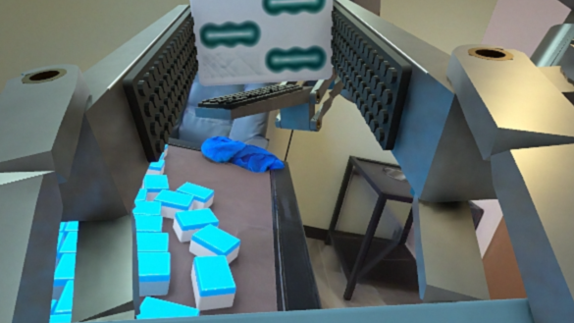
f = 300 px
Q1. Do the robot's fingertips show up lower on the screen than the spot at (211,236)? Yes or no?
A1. No.

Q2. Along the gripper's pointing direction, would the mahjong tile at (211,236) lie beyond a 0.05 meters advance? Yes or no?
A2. Yes.

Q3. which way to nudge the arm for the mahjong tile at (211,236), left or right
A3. Left.

